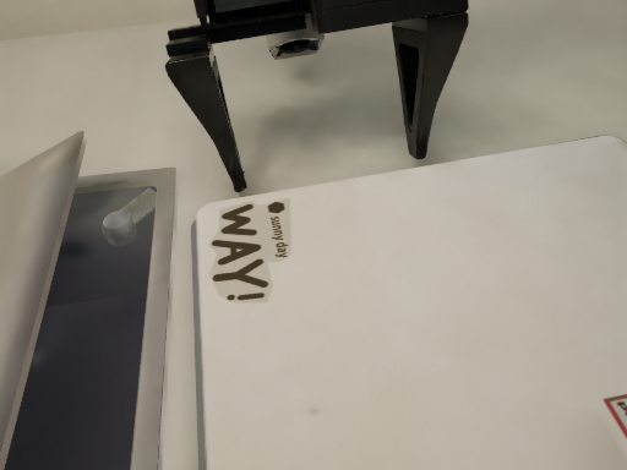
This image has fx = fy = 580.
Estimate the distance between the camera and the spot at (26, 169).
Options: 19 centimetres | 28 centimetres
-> 28 centimetres
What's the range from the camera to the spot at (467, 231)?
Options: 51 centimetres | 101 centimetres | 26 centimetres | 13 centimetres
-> 26 centimetres
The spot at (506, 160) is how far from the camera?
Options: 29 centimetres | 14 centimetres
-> 29 centimetres
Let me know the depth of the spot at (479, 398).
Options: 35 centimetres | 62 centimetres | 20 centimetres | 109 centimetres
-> 20 centimetres
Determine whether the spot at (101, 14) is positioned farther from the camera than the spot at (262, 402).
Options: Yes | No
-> Yes
